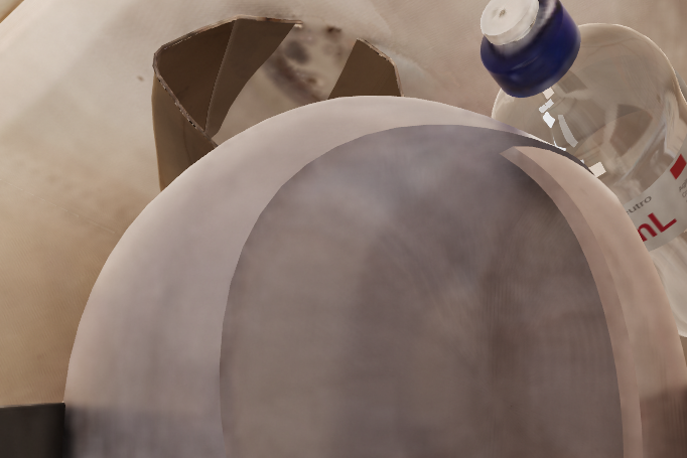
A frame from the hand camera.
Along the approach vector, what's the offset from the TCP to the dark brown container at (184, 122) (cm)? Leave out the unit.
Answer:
20.6
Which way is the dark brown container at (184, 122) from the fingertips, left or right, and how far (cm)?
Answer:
left 7.6
